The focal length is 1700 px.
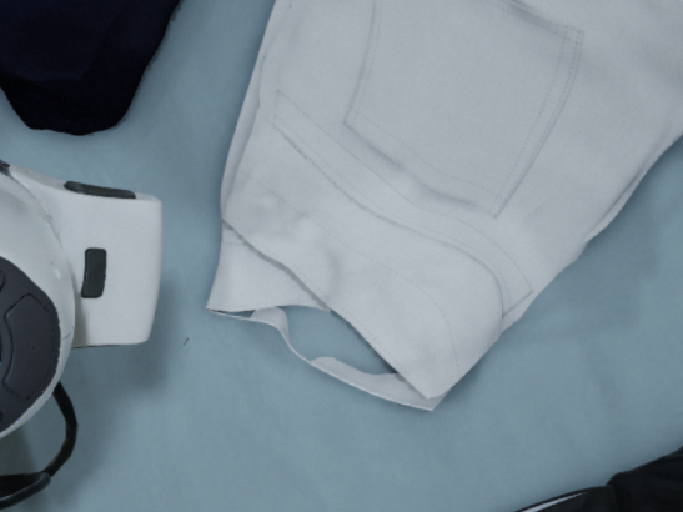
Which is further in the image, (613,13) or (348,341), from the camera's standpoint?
(348,341)

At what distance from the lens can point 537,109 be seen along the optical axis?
42.51 inches

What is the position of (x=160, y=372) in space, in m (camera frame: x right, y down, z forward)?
(-0.120, 0.077, 1.129)

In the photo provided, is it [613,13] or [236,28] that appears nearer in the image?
[613,13]

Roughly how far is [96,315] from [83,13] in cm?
43.3

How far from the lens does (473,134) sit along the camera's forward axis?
3.549 ft

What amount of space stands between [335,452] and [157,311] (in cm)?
15.0

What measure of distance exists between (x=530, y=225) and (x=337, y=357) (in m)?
0.153

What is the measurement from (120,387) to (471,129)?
28.8cm

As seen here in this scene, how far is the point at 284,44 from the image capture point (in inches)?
43.41

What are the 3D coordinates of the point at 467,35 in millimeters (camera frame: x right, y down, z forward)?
(80, -139, 1076)

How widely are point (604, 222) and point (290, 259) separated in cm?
20.4

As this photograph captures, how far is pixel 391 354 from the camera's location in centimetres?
107.4

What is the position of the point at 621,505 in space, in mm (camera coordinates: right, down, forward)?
(175, 156, 1067)

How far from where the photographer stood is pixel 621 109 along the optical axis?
1071 millimetres

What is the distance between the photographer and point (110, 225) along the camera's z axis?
70.7 cm

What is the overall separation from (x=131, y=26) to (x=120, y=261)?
0.411m

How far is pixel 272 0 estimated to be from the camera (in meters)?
1.118

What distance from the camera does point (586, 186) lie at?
3.564 feet

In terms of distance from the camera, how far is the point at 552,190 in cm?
108.9

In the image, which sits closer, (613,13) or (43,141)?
(613,13)
